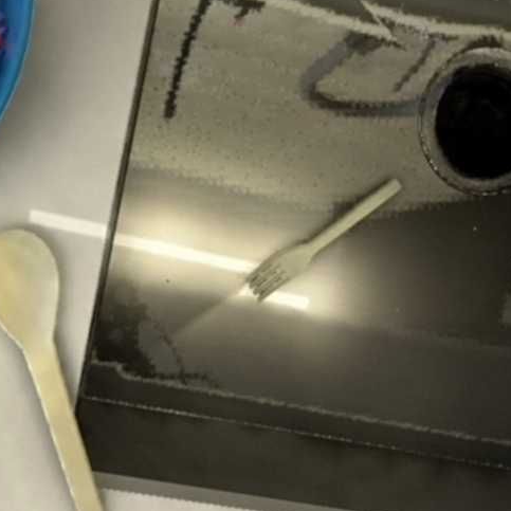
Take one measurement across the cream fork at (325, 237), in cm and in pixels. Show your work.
Actual size ≈ 14.6 cm
Edge pixels: (250, 289), (400, 186)
Apparent size = √((400 - 250)² + (289 - 186)²) = 182 px
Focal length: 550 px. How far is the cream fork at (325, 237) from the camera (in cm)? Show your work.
Distance from the camera = focal length × actual size / apparent size = 550 × 14.6 / 182 = 44.1 cm
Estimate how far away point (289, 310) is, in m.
0.44
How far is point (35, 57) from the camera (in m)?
0.23
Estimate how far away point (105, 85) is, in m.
0.24
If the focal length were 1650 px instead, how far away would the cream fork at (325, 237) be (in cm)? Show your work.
Distance from the camera = focal length × actual size / apparent size = 1650 × 14.6 / 182 = 132.4 cm
